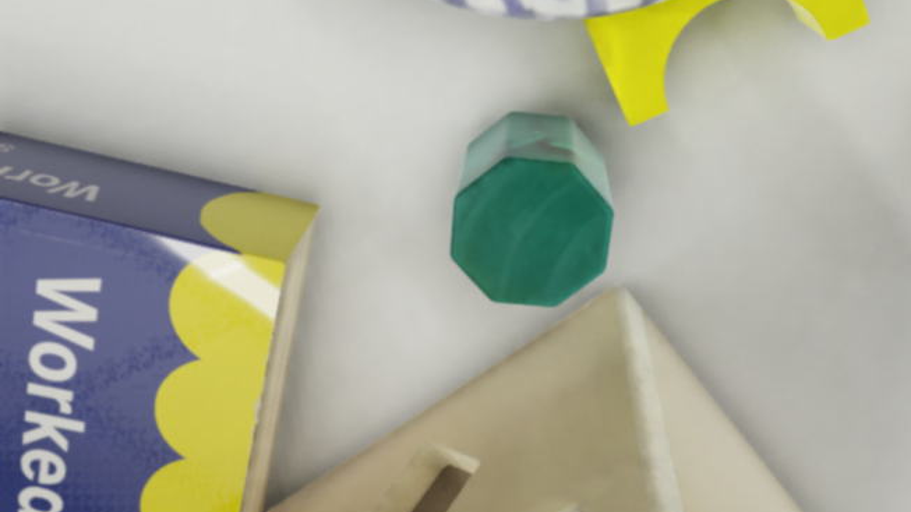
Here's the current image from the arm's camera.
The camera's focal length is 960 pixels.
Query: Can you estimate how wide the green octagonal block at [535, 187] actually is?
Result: Something like 3.8 cm.
